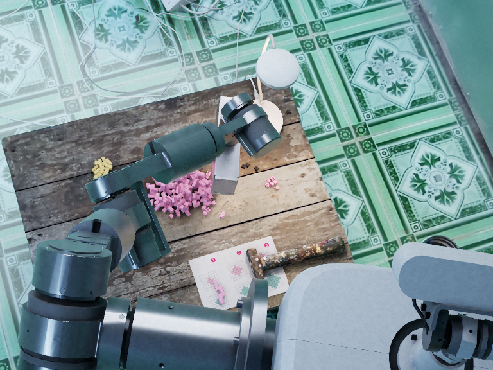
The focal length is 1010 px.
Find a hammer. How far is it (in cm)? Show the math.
Location: (298, 252)
Endpoints: (249, 264), (342, 252)
Size in pixels = √((342 - 249)² + (264 - 252)²) = 94 px
True size ≈ 19.3 cm
Depth = focal length × true size / size in pixels = 1010 × 19.3 / 94 = 207.4 cm
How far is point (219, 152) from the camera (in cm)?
163.5
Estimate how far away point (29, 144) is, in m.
2.063
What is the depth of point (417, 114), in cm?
251.5
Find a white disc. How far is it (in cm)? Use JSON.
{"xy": [285, 73], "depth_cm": 180.2}
